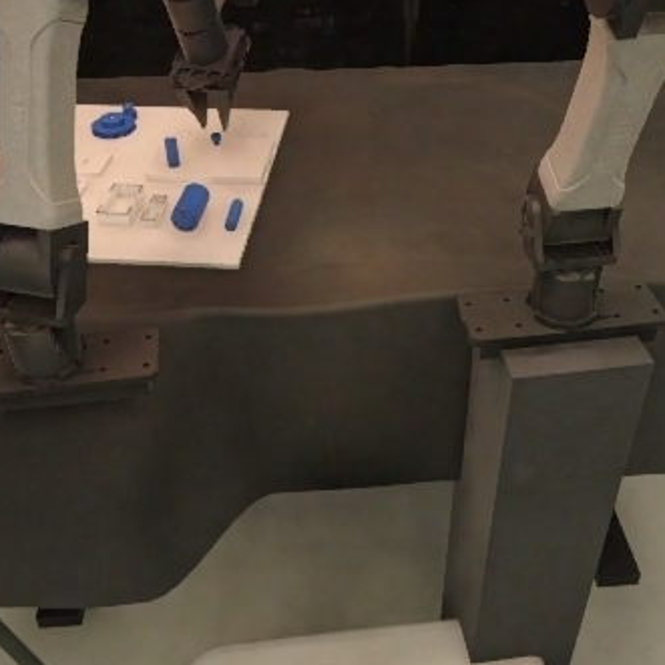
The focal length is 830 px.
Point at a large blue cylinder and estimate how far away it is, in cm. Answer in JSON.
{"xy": [191, 213], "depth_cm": 95.9}
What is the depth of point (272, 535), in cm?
151.1
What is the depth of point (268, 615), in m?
1.384
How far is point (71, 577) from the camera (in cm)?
89.1
